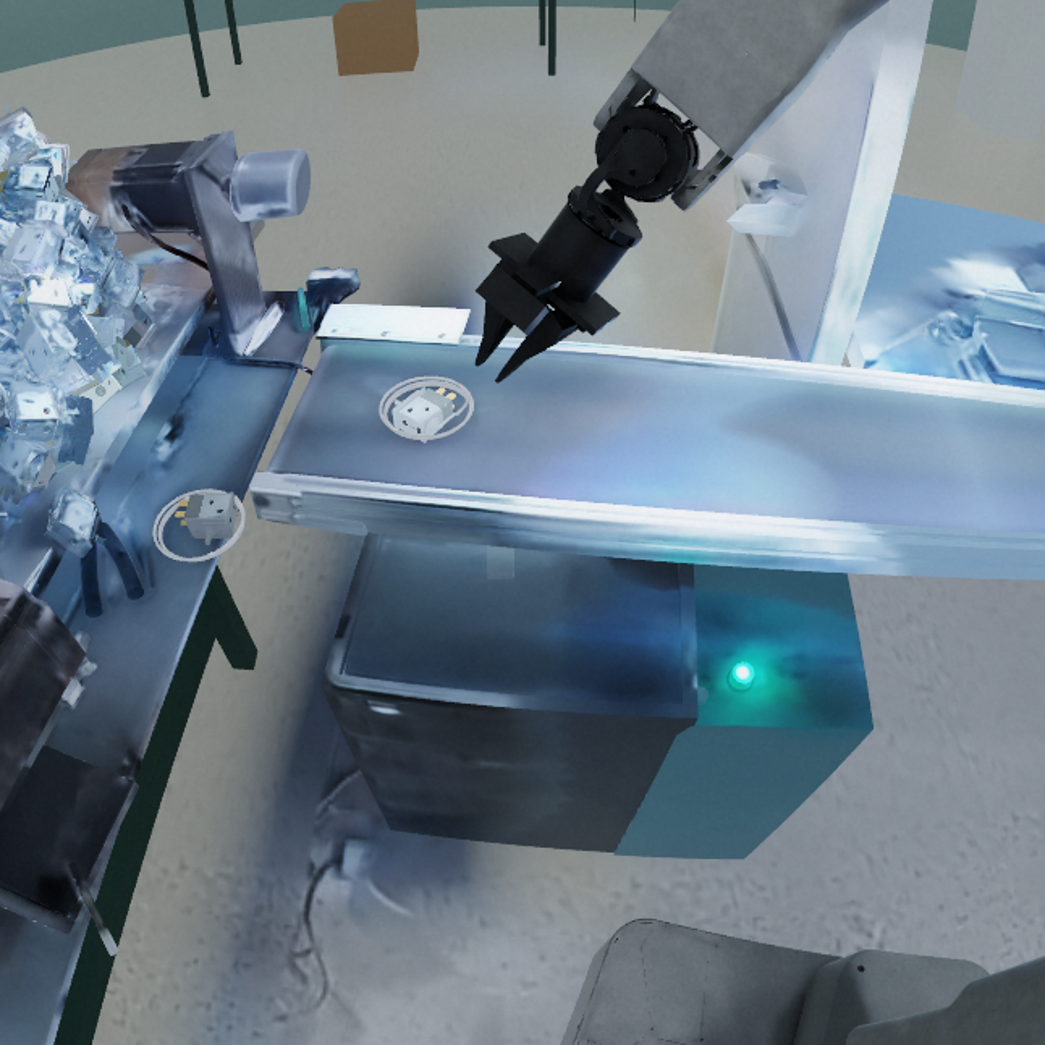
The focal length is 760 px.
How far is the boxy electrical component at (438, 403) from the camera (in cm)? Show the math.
True span ≈ 8.5 cm
Opposite edges: (383, 421), (470, 394)
Span in the image = sqrt((470 - 383)^2 + (421 - 394)^2) = 91 px
Distance from the camera = focal length * true span / span in the image = 760 * 8.5 / 91 = 71.0 cm
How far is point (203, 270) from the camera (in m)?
0.844
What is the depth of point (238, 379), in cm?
81.9
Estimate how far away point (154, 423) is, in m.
0.771
